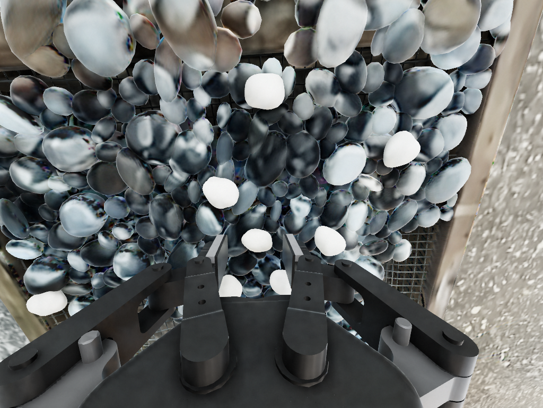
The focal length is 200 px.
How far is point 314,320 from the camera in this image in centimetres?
6.0

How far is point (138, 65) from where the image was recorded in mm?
115

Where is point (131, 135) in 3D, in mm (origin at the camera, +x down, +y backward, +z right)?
(-44, -131, -90)

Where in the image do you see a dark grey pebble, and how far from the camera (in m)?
[12,222], 0.137 m

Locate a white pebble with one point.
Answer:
[257,238]

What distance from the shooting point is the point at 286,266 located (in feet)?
0.46

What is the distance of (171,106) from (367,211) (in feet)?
0.52

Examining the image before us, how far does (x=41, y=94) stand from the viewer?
0.393ft

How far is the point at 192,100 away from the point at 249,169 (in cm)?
5.6

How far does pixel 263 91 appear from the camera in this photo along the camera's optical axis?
0.12 metres

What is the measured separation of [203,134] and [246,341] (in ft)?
0.39

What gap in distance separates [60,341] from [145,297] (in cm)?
2.7

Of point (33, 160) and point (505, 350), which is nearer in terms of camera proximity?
point (33, 160)

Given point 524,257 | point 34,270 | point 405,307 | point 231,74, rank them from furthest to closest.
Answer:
point 524,257, point 34,270, point 231,74, point 405,307

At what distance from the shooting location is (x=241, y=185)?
150mm

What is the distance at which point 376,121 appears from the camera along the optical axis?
139 millimetres

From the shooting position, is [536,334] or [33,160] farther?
[536,334]

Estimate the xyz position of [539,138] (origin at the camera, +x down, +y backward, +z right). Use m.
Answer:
(-0.068, -0.214, 0.280)

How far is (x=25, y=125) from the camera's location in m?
0.12
